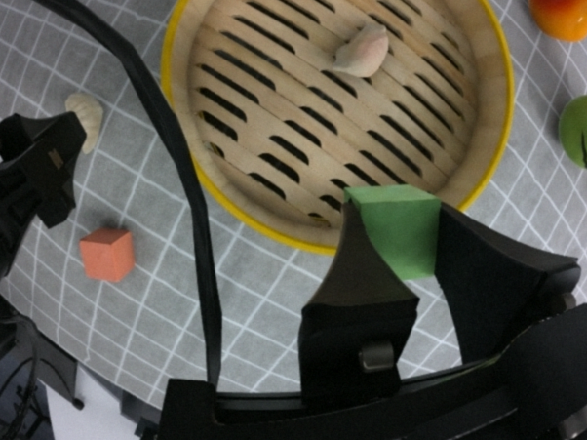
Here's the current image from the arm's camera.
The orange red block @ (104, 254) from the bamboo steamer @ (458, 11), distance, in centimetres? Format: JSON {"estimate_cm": 32.5}
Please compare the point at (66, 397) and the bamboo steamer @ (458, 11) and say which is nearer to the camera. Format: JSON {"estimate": "bamboo steamer @ (458, 11)"}
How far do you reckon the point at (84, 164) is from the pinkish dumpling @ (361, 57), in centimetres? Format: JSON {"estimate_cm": 23.5}
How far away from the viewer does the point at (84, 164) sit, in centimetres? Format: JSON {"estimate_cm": 20.6}
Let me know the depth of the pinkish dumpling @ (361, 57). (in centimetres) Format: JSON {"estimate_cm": 14.8}
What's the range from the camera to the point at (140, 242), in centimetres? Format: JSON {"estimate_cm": 23.0}
